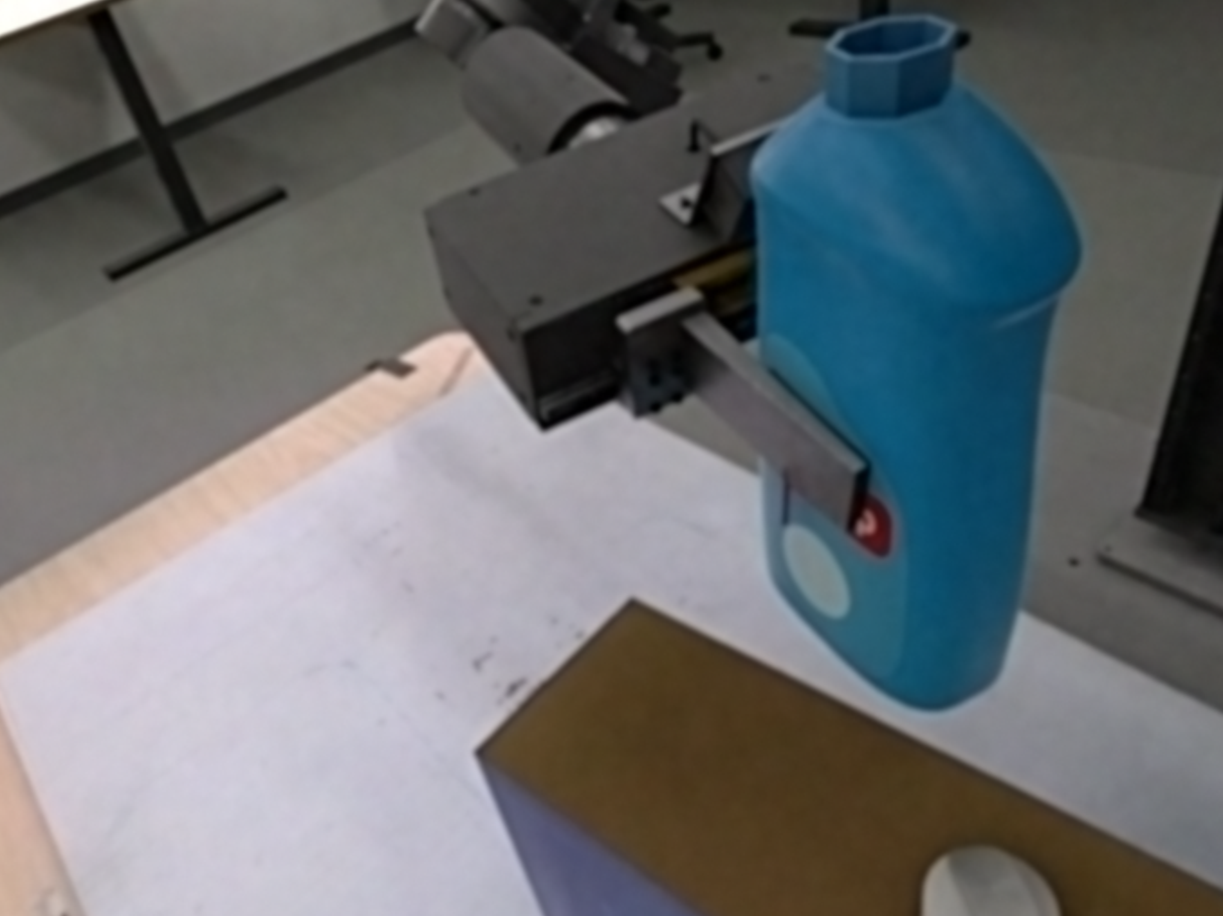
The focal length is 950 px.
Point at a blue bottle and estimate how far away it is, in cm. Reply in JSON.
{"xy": [879, 172], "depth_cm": 20.2}
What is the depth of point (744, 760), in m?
0.319
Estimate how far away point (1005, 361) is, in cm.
21.4
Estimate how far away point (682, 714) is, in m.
0.338
